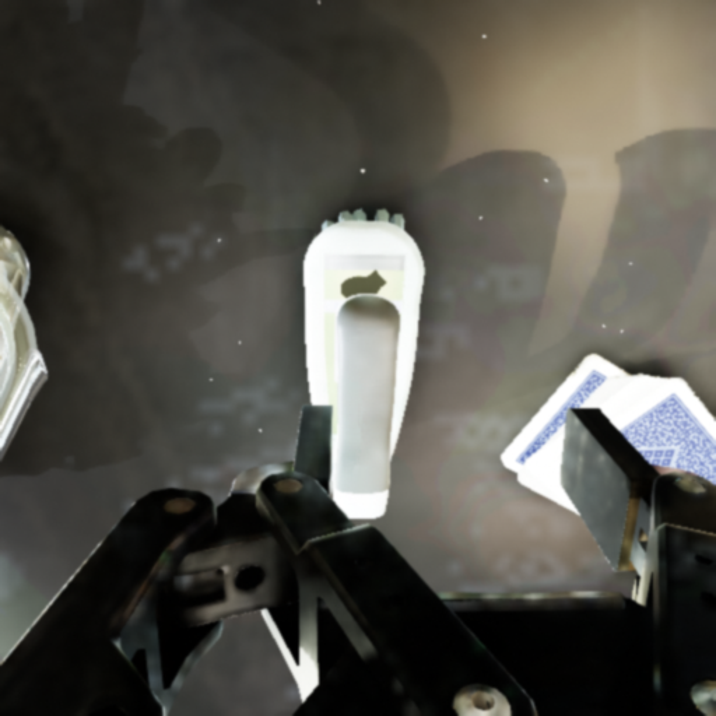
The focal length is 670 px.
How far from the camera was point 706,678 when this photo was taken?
0.073 meters

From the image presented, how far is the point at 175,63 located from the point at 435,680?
20.7 centimetres

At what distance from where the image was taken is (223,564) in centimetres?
11.3

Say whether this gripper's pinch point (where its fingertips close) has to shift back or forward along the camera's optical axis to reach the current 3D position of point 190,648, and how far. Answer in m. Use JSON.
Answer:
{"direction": "back", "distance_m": 0.059}

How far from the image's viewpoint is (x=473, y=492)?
30.7 centimetres

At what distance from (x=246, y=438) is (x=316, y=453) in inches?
6.17

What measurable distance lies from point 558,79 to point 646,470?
148 mm

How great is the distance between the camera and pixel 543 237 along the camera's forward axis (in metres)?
0.250

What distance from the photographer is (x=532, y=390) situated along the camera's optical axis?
0.925ft

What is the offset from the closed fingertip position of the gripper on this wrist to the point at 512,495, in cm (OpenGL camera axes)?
(4.9, -4.4, -13.7)

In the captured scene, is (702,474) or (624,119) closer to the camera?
(624,119)

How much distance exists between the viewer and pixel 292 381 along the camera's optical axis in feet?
0.903

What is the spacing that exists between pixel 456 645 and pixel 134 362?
21.8 centimetres

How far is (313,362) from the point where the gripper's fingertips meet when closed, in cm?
8.0

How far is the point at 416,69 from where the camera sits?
0.221 metres

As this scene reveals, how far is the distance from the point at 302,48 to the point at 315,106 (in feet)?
0.060

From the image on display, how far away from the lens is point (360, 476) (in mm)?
219

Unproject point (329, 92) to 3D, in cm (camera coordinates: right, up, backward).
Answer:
(-1.0, 8.9, -22.3)

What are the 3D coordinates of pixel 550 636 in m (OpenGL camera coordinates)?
(0.026, -0.037, -0.089)

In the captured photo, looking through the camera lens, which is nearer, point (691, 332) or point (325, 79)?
point (325, 79)

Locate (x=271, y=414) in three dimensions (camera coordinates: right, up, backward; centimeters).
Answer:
(-3.6, -2.4, -28.3)

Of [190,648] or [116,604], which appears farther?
[190,648]

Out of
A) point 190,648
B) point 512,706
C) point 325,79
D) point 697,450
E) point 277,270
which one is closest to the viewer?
point 512,706

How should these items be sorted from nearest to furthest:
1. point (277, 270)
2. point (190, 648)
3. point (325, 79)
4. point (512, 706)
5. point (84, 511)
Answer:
point (512, 706), point (190, 648), point (325, 79), point (277, 270), point (84, 511)

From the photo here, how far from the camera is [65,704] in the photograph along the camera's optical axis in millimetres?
74

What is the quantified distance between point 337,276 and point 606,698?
16.4 centimetres

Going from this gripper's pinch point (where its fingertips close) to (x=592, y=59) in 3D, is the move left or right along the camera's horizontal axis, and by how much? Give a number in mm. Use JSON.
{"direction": "right", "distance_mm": 55}
